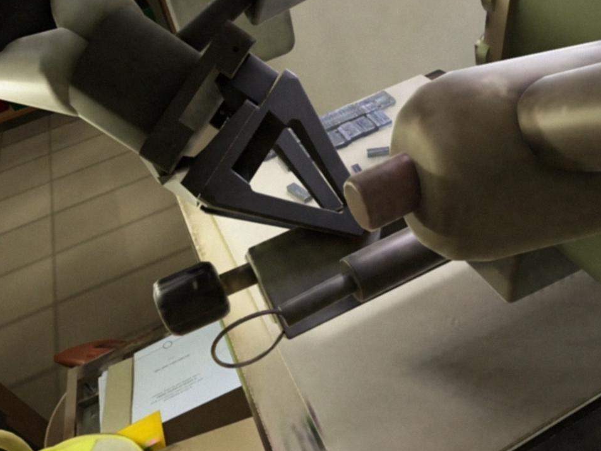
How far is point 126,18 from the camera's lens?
20.5 cm

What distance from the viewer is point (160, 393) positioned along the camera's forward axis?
684mm

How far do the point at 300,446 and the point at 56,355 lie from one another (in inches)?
32.09

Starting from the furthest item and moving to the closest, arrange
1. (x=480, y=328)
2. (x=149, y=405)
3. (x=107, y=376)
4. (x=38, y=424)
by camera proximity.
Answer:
(x=38, y=424)
(x=107, y=376)
(x=149, y=405)
(x=480, y=328)

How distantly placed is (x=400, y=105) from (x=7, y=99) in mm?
339

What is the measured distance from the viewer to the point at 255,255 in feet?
0.73

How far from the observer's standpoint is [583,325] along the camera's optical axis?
270mm

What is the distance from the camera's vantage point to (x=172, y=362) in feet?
2.39

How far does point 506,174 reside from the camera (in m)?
0.08

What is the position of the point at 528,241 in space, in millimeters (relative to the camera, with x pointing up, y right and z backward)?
(-3, 42, -91)

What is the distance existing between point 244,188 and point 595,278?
131 mm

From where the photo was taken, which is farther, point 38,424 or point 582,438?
point 38,424

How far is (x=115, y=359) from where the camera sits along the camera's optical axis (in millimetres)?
789

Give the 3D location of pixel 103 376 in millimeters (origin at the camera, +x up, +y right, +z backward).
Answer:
(-247, -322, -761)

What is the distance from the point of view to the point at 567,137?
73 mm

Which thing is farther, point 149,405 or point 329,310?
point 149,405

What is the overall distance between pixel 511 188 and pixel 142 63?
16.8cm
